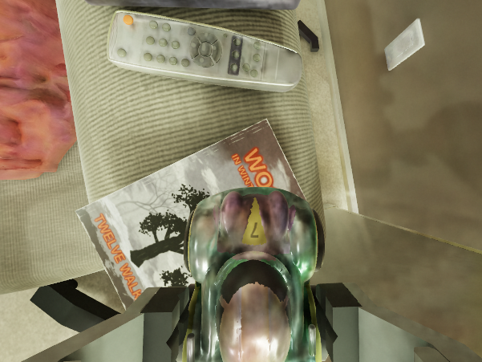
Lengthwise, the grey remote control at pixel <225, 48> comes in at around 16.8 centimetres.
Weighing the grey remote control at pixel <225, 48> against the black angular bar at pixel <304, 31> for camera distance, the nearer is the grey remote control.
